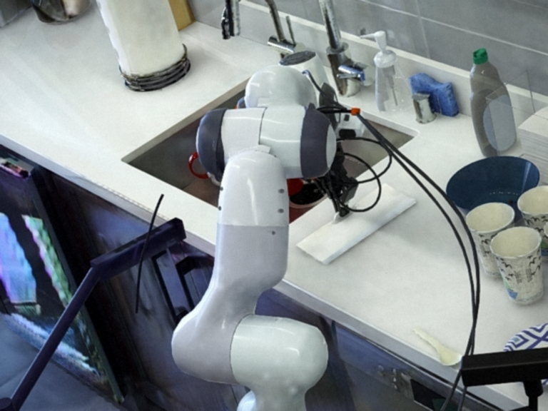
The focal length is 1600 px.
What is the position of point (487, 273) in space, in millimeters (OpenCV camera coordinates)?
(381, 121, 2846)

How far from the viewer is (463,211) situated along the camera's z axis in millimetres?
2947

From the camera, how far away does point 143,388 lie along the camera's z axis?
405.9 centimetres

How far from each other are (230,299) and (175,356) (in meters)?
0.134

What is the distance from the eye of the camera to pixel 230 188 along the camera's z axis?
94.16 inches

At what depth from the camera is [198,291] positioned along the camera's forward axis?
3.419 metres

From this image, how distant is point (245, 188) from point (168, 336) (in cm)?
141.6

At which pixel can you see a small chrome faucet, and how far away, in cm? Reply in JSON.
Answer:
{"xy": [275, 40], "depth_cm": 366.0}

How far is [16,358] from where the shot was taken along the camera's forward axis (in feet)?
14.917

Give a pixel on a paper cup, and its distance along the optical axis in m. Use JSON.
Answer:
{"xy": [511, 247], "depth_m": 2.771}

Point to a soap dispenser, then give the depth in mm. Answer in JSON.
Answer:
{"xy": [389, 80], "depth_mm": 3361}

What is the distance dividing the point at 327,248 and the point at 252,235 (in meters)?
0.680

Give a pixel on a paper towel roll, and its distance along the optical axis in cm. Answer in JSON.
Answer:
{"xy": [148, 50], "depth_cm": 373.1}

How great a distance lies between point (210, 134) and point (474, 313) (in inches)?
19.90

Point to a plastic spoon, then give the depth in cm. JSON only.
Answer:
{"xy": [451, 355], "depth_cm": 269.1}

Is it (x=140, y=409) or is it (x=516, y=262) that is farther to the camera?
(x=140, y=409)

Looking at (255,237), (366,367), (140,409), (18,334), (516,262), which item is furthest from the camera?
(18,334)

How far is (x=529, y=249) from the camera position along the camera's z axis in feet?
9.073

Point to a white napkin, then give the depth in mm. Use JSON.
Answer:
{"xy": [332, 243], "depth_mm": 3050}

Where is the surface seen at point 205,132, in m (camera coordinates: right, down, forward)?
(-0.106, -0.113, 2.475)

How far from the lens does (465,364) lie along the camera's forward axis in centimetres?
209.0

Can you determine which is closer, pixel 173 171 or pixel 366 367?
pixel 366 367

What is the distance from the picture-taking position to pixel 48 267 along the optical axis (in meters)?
3.942
